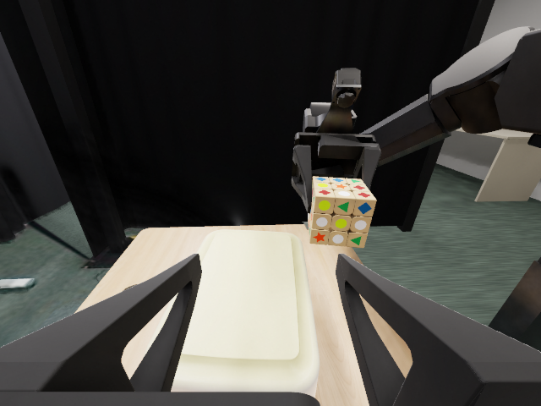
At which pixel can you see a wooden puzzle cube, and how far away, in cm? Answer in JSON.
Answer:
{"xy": [342, 209], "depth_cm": 21.1}

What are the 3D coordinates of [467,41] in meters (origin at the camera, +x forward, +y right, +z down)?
(1.310, 1.184, -0.971)

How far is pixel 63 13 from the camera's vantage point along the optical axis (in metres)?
1.169

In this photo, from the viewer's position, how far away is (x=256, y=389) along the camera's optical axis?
0.608 feet

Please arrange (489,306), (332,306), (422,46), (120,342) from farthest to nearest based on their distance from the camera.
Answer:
(422,46)
(489,306)
(332,306)
(120,342)

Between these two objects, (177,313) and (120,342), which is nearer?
(120,342)

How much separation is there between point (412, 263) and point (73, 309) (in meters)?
2.072

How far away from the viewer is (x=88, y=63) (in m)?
1.270

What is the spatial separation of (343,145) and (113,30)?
1.590m

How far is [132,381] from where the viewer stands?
83 millimetres

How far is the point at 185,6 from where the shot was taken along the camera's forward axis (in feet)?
3.801

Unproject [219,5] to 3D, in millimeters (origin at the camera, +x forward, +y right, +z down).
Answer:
(1155, -270, -1044)

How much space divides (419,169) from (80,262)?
2514 millimetres

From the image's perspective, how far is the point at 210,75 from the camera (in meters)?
1.285

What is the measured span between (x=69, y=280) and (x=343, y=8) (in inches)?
87.92

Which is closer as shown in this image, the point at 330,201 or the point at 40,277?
the point at 330,201

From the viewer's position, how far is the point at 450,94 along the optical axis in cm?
36.6

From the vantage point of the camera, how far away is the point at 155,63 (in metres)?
1.266
